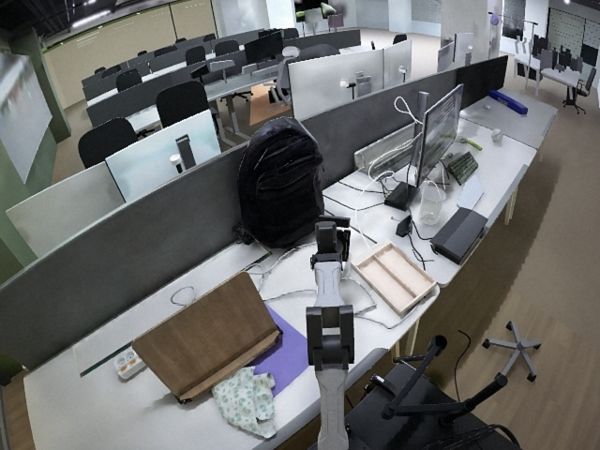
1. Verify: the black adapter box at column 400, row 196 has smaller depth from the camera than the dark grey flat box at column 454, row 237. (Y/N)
N
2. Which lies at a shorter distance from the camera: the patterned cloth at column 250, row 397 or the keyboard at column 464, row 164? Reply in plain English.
Between the keyboard at column 464, row 164 and the patterned cloth at column 250, row 397, the nearer to the camera turns out to be the patterned cloth.
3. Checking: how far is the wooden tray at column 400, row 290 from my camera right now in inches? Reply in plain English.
The distance between the camera and the wooden tray at column 400, row 290 comes out to 39.5 in.
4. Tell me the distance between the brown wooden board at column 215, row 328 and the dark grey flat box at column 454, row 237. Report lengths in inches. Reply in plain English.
The 3D distance between the brown wooden board at column 215, row 328 and the dark grey flat box at column 454, row 237 comes to 37.1 in.
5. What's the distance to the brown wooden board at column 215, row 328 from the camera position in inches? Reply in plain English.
The distance between the camera and the brown wooden board at column 215, row 328 comes out to 31.6 in.
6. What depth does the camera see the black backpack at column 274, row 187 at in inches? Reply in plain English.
From the viewpoint of this photo, the black backpack at column 274, row 187 is 42.0 in away.
